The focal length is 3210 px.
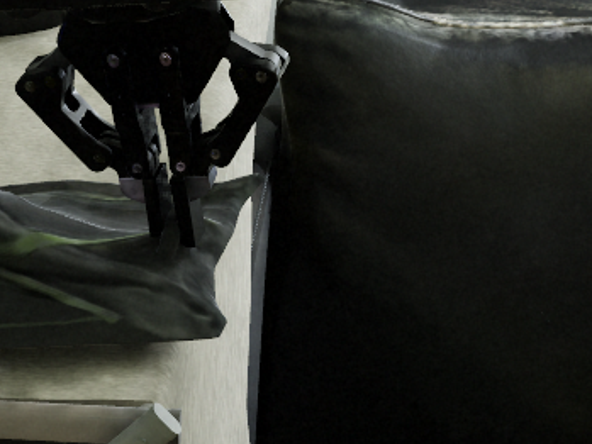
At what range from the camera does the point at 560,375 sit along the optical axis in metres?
2.799

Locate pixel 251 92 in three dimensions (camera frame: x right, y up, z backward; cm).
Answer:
(-2.1, 6.1, -150.8)

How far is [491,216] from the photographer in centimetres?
280.2

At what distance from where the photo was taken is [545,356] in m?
2.801

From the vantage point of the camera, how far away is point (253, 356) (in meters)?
2.720

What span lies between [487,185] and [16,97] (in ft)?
3.371

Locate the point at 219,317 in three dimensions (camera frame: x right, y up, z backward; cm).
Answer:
(-3.6, -4.5, -152.0)

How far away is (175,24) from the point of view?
1503 millimetres

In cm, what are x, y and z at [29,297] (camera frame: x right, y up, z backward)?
(-12.5, -3.5, -151.5)

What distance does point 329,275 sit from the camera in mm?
2818

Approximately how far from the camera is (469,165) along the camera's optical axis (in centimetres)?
280.2

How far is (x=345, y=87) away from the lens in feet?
9.208

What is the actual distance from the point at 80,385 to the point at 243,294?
1.854 feet

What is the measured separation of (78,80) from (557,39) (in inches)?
40.76

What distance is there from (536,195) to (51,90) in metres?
1.312

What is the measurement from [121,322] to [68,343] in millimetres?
27

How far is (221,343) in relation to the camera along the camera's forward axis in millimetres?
1871
